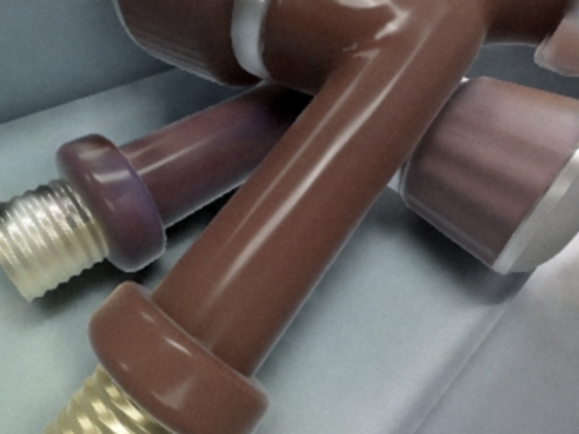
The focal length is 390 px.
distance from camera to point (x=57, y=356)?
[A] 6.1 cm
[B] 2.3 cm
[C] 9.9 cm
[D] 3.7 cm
A

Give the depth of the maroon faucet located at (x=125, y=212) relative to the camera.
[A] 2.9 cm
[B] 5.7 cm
B

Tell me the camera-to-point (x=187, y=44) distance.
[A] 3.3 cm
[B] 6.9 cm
B

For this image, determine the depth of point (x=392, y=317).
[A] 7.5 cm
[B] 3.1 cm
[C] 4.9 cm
A

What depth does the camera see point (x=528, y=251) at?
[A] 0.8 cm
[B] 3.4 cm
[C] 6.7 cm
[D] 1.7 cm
C

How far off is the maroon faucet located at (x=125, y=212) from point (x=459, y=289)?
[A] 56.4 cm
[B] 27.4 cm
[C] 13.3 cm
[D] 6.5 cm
D

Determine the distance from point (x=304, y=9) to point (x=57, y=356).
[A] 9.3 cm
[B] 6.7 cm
B

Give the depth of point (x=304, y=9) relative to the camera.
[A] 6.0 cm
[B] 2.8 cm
A

